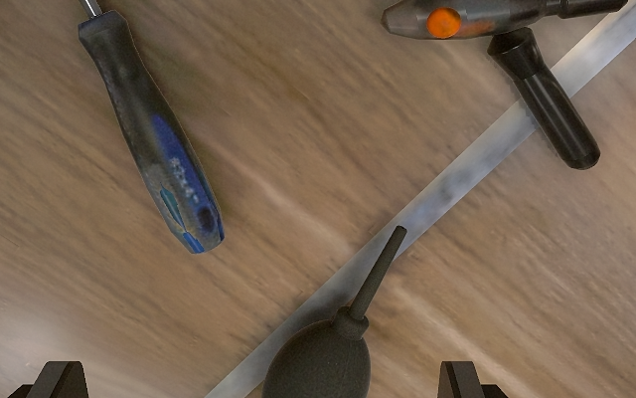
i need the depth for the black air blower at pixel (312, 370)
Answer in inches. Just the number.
12.6
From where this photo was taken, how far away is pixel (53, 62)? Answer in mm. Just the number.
298
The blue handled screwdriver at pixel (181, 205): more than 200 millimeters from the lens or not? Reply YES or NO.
YES.
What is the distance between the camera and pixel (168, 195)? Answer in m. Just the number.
0.298
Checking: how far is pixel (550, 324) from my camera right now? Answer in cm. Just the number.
36.3
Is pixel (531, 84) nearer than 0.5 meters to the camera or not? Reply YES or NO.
YES.
